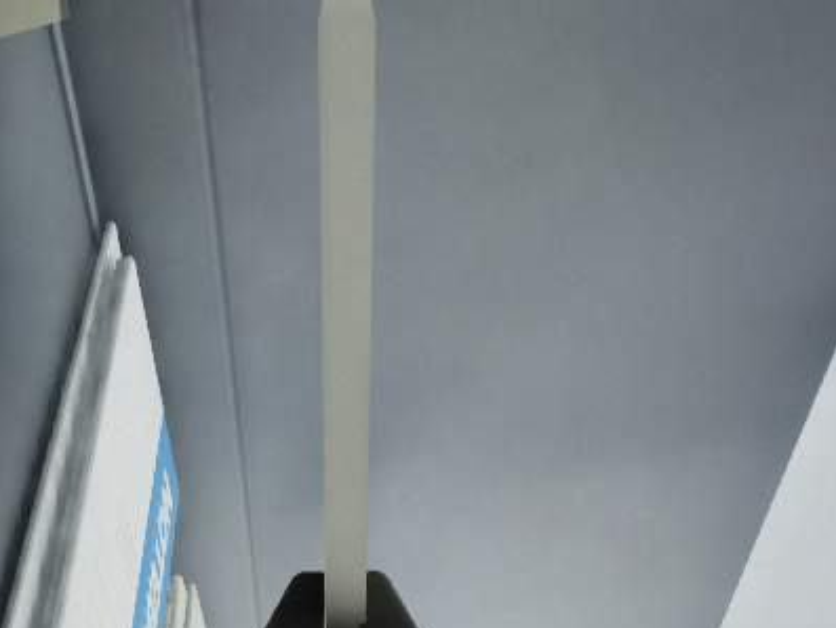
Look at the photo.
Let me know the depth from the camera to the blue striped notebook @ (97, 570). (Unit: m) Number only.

0.411

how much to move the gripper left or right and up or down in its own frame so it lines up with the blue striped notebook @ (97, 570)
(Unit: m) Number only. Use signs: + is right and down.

[-0.087, 0.191]

